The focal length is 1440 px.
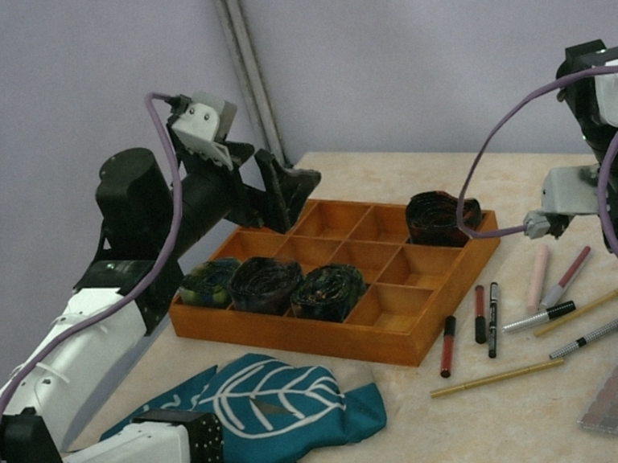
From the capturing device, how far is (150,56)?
1946mm

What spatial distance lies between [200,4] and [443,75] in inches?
14.20

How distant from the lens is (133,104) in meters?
1.915

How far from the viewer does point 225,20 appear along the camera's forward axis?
6.848 ft

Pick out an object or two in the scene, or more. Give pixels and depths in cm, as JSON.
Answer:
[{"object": "dark rolled fabric", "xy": [321, 293], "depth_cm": 173.5}, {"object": "gold pencil", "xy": [601, 301], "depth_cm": 169.2}, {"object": "pink tube", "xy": [534, 299], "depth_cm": 171.4}]

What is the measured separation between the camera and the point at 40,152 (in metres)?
1.750

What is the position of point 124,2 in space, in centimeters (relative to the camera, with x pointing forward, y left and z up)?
(189.0, 24.2, 30.0)

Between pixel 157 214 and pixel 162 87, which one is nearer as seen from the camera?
pixel 157 214

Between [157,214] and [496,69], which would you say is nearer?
[157,214]

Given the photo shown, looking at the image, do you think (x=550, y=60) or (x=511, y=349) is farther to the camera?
(x=550, y=60)

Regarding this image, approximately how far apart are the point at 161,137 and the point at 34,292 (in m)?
0.514

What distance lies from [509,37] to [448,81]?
0.121 m

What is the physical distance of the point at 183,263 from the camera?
2.034m

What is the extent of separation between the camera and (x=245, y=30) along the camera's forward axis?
2095 millimetres

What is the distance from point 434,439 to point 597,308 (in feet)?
0.899

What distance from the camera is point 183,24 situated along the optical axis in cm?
201.6

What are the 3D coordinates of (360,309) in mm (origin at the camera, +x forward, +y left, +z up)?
(1735, -63, -95)

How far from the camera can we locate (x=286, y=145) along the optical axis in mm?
2210
